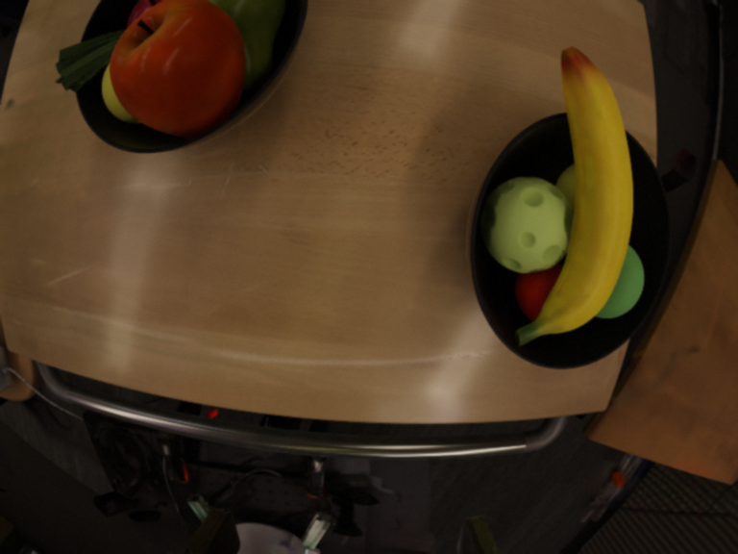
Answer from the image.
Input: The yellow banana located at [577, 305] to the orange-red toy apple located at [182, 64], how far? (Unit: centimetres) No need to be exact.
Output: 24 centimetres
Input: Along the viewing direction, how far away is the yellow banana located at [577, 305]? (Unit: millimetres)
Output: 181 millimetres
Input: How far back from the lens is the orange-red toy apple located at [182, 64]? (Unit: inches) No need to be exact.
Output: 5 inches
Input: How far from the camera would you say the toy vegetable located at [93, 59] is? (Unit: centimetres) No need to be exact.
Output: 15 centimetres
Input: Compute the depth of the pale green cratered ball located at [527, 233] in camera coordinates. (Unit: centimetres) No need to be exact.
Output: 19 centimetres
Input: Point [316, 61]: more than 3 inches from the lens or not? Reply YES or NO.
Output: YES
